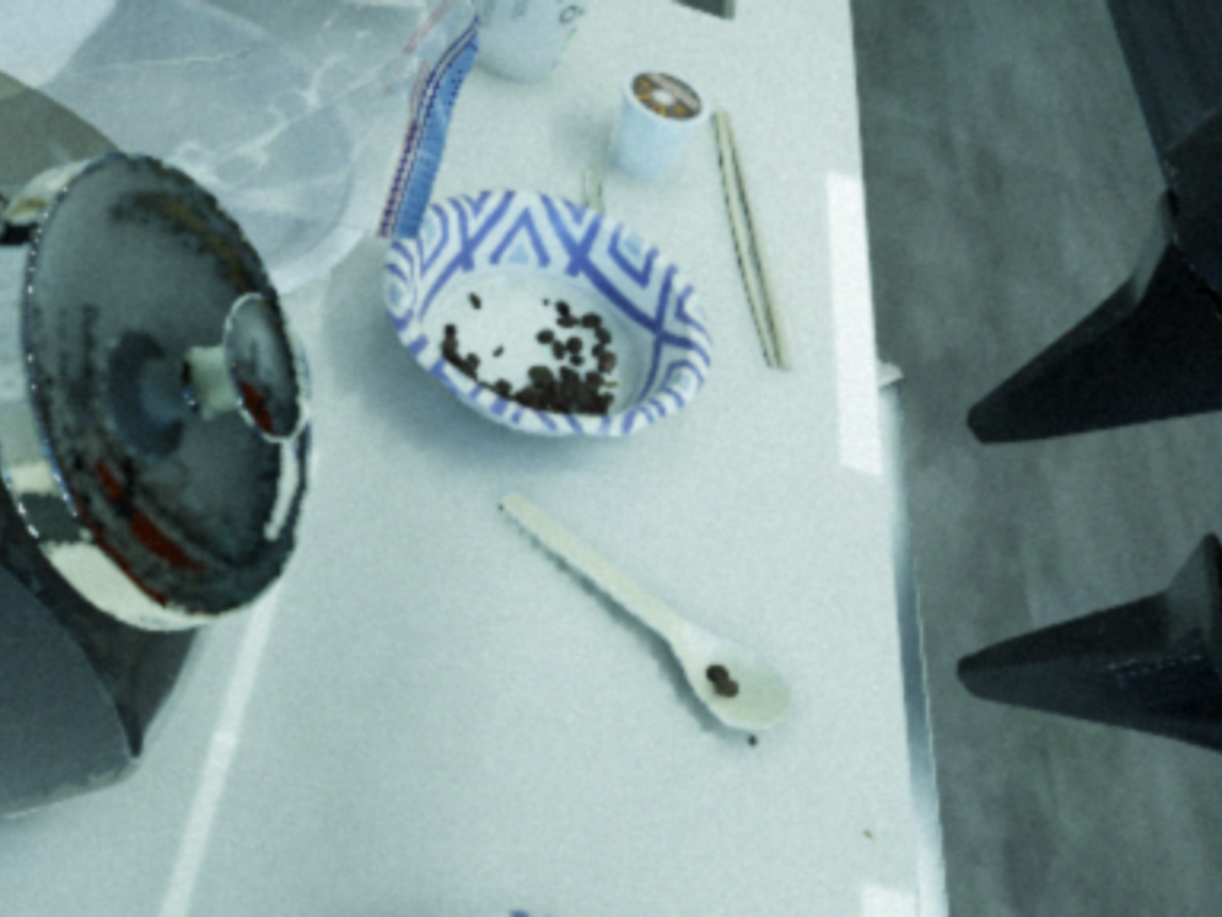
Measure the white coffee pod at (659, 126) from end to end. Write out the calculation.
Actual size: about 6.1 cm
Endpoints: (649, 181), (670, 70)
Size in the image = sqrt((670 - 649)^2 + (181 - 70)^2) = 113 px
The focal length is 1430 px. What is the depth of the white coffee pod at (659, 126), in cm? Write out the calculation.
Depth = focal length * actual size / size in the image = 1430 * 6.1 / 113 = 77.2 cm
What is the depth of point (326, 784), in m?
0.497
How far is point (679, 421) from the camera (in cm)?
66.9
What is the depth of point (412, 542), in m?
0.576
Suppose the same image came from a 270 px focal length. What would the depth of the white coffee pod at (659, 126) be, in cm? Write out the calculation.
Depth = focal length * actual size / size in the image = 270 * 6.1 / 113 = 14.6 cm
